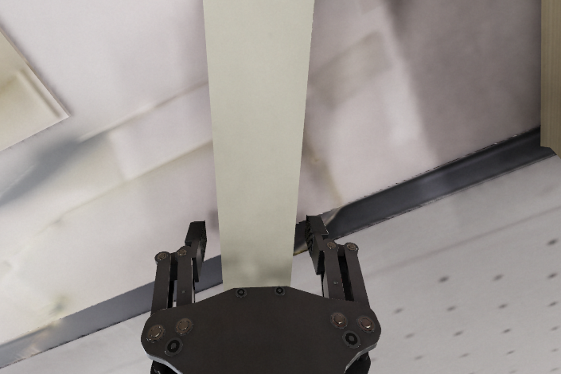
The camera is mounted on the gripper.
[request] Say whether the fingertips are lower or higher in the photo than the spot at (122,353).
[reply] In the photo, the fingertips appear higher than the spot at (122,353).
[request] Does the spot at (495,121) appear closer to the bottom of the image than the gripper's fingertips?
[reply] No.
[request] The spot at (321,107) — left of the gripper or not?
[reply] No.
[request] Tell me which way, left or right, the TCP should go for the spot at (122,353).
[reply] Left, I think.
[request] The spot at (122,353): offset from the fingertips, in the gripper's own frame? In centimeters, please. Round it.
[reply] You'd move 11 centimeters left, 14 centimeters down and 1 centimeter forward.
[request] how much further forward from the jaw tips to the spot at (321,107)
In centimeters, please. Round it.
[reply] About 1 centimeter along the axis.
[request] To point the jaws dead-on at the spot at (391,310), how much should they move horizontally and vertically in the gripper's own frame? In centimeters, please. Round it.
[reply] The alignment correction needed for the spot at (391,310) in the end effector's frame is 11 centimeters right and 10 centimeters down.
